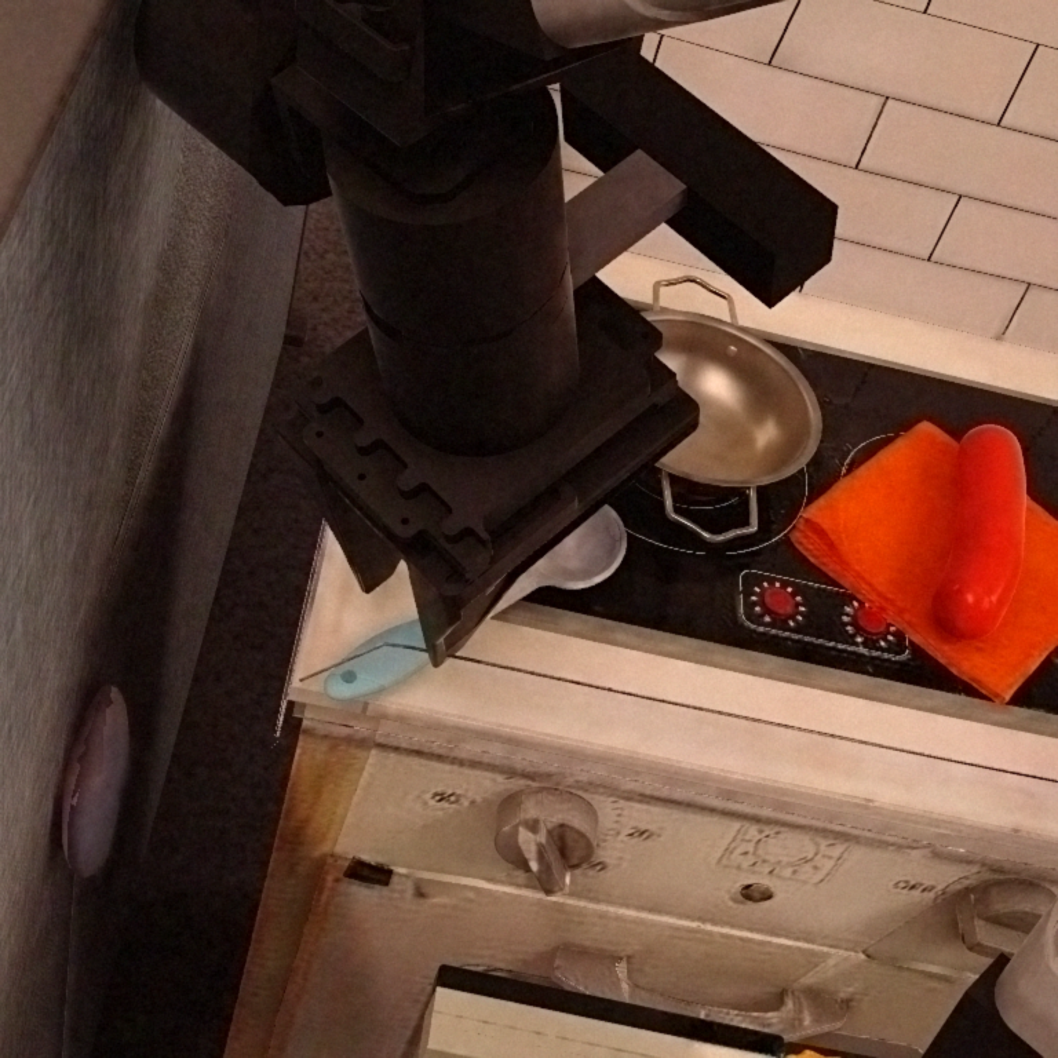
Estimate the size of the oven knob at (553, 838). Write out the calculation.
Real size: about 4.0 cm
Endpoints: (500, 801), (588, 862)
Size in pixels = sqrt((588 - 500)^2 + (862 - 801)^2) = 107 px
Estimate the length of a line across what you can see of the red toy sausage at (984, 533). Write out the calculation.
Real size: about 2.6 cm
Endpoints: (954, 528), (1023, 540)
Size in pixels = sqrt((1023 - 954)^2 + (540 - 528)^2) = 70 px
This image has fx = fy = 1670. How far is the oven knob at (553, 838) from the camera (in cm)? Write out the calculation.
Distance = focal length * real size / size in pixels = 1670 * 4.0 / 107 = 62.4 cm
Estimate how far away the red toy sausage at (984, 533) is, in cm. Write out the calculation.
Distance = focal length * real size / size in pixels = 1670 * 2.6 / 70 = 62.0 cm
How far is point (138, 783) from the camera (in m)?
1.019
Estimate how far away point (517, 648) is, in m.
0.600
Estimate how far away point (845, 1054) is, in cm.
75.0
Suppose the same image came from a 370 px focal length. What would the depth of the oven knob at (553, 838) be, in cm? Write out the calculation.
Distance = focal length * real size / size in pixels = 370 * 4.0 / 107 = 13.8 cm
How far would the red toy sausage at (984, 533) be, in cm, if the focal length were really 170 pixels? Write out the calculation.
Distance = focal length * real size / size in pixels = 170 * 2.6 / 70 = 6.3 cm
